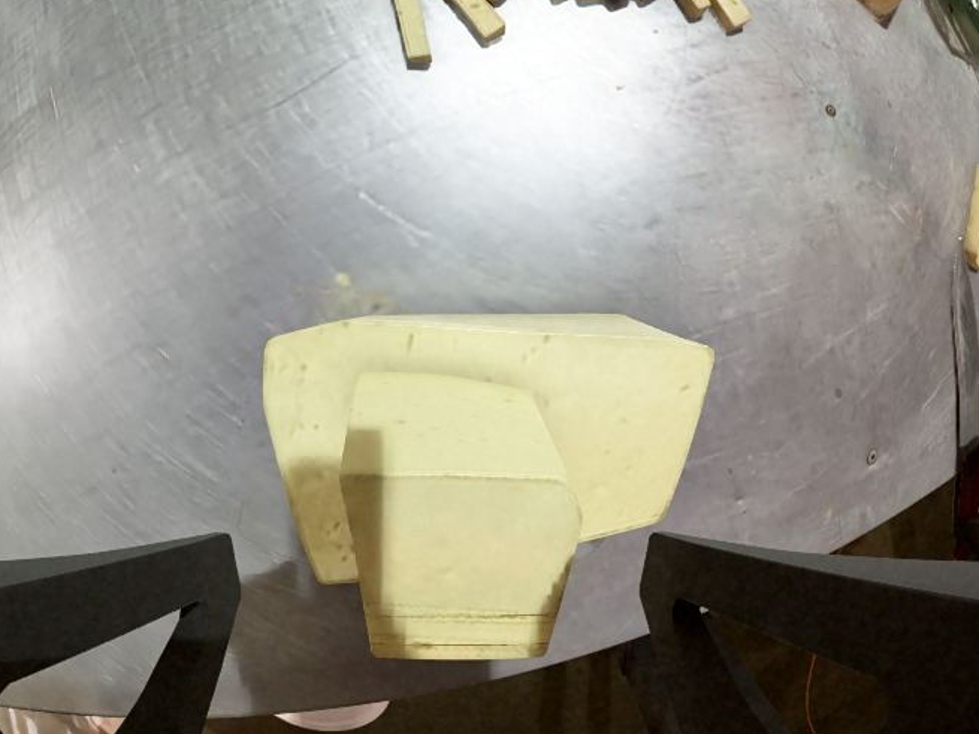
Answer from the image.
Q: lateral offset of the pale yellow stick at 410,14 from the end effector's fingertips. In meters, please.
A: Left: 0.012 m.
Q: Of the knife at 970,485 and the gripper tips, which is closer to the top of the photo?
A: The knife at 970,485.
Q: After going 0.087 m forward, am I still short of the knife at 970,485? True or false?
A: True.
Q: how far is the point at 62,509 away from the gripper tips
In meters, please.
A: 0.276 m.
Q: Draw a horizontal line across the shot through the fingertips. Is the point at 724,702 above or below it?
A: Below.
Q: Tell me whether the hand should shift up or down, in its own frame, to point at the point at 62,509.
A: Down.
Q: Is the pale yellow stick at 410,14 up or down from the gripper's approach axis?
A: Up.
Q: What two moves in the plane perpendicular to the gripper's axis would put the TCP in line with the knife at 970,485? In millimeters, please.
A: Right: 407 mm and down: 68 mm.
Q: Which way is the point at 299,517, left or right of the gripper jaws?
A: Left.
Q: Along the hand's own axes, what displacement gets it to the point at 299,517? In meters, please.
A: Left: 0.052 m, down: 0.036 m and forward: 0.089 m.
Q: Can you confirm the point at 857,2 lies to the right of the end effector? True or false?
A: True.
